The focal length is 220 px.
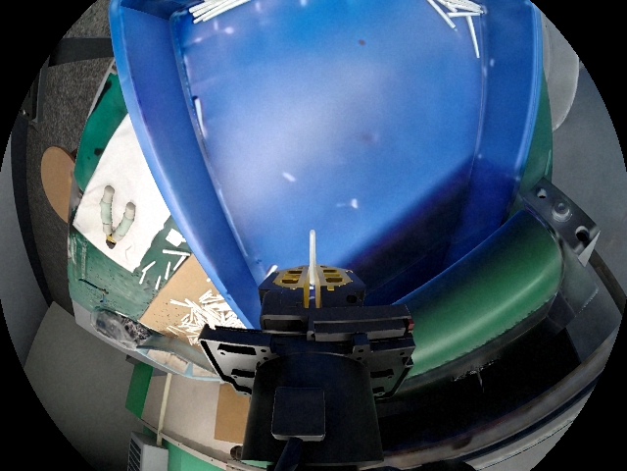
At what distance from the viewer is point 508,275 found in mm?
136

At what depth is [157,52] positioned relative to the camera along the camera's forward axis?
10.8cm

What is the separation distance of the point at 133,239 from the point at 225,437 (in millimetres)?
616

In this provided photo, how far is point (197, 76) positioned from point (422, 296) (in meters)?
0.315

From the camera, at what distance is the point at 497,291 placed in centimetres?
14.1

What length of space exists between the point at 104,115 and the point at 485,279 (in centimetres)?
45.3

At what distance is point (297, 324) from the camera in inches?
3.90

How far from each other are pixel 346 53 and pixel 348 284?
0.649 feet

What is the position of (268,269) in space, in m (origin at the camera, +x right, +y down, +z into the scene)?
(-0.068, 0.052, 0.331)

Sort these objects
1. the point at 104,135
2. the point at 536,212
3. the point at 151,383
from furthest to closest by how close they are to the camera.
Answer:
the point at 151,383, the point at 104,135, the point at 536,212

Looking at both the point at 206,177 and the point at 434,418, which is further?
the point at 434,418

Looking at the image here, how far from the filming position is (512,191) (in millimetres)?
174

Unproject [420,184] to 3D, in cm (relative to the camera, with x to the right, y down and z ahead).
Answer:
(13.4, -6.3, 24.8)

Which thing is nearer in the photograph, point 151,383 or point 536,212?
point 536,212

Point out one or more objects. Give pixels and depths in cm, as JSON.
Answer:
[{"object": "cardboard sheet", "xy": [193, 285], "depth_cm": 35.4}]

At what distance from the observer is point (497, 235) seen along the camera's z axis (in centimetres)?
16.4

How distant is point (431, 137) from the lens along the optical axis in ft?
0.683

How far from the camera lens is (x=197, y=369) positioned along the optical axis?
661 mm
